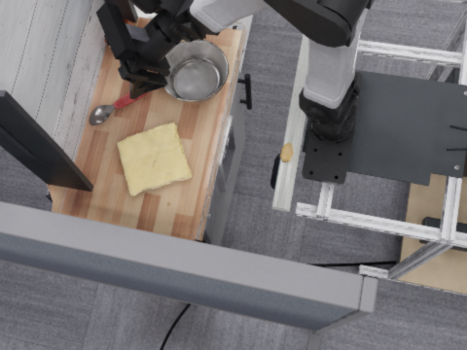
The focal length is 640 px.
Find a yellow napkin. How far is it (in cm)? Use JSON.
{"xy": [153, 166], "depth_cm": 111.6}
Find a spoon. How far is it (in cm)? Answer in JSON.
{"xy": [102, 110], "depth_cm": 115.1}
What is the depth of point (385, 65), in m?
1.729
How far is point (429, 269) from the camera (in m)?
1.486
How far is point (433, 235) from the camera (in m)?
1.030
